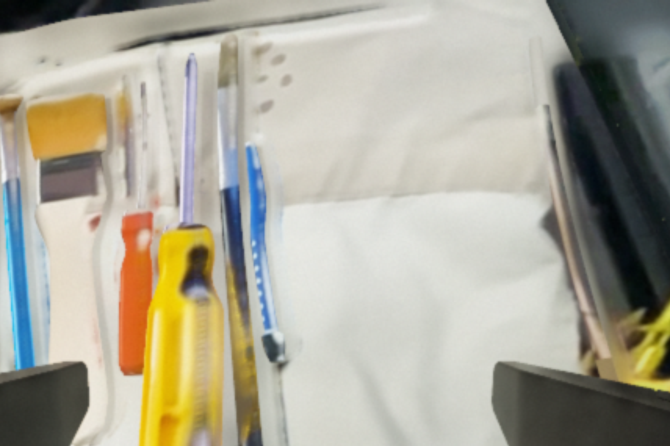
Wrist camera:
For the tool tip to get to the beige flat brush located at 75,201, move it 9.1 cm left, 3.7 cm up and 11.2 cm forward.
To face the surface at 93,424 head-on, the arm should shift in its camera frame down.
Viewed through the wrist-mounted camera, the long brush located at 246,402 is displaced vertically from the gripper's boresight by 3.5 cm down.
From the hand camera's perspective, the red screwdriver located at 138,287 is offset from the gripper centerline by 0.5 cm up.
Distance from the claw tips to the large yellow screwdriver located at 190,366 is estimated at 7.8 cm.
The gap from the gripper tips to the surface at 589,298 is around 14.6 cm.
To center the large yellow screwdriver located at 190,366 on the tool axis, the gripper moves 3.6 cm left and 1.8 cm down.
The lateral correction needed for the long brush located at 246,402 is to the left.
